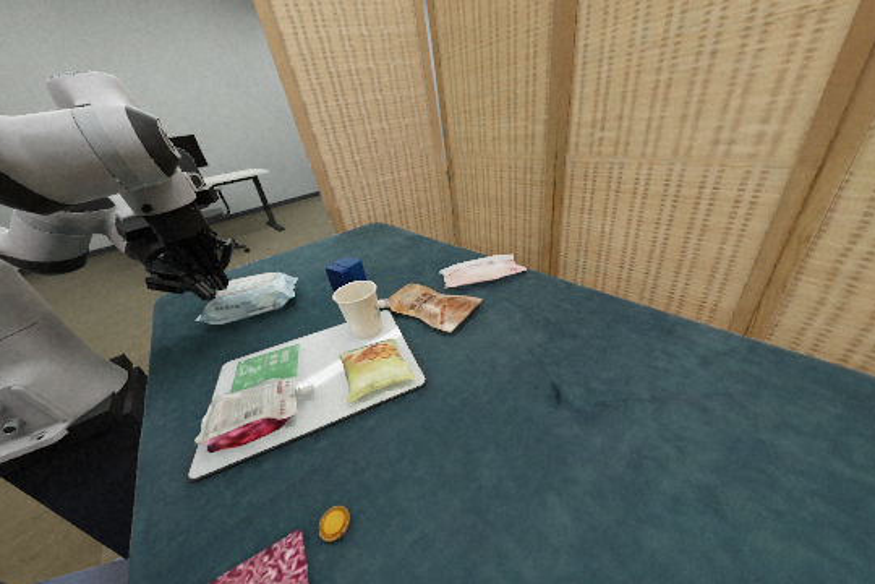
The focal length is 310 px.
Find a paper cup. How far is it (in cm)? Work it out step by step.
Pixel: (367, 325)
Edges: (350, 283), (376, 335)
Span in pixels = √((376 - 350)² + (335 - 283)²) = 58 px
True span ≈ 10.4 cm
Depth = focal length · true span / span in pixels = 310 · 10.4 / 58 = 55.6 cm
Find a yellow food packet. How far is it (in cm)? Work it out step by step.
Pixel: (386, 359)
Edges: (345, 377), (401, 356)
Span in pixels = √((401 - 345)² + (377 - 356)²) = 60 px
True span ≈ 8.5 cm
Depth = focal length · true span / span in pixels = 310 · 8.5 / 60 = 43.9 cm
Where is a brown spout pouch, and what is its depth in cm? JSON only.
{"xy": [431, 305], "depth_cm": 57.9}
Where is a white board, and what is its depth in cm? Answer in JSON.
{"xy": [315, 412], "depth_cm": 41.6}
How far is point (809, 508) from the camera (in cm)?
26.4
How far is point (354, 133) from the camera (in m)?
1.041
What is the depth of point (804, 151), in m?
0.518
